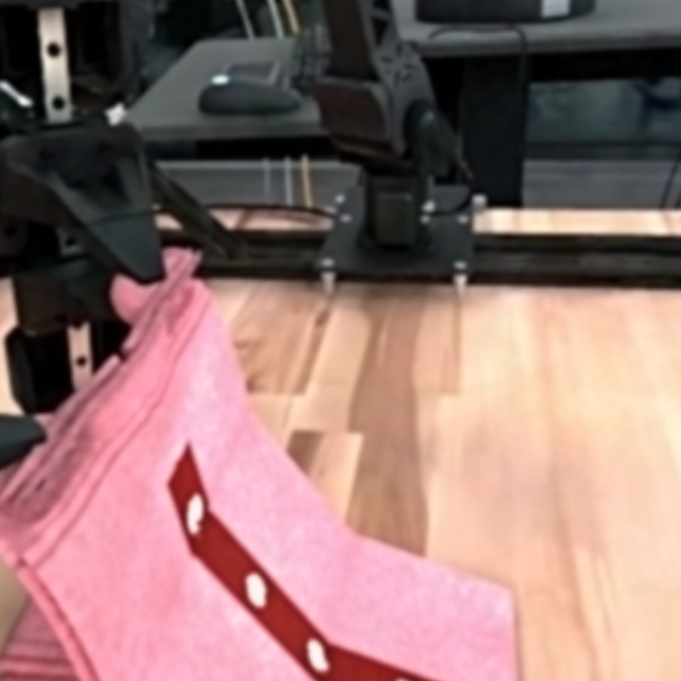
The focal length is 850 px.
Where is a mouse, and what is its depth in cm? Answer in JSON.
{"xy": [267, 94], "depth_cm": 95.2}
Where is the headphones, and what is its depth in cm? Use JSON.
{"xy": [462, 7], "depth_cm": 94.0}
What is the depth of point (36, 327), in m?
0.36
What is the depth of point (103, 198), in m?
0.33
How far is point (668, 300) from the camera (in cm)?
65.2
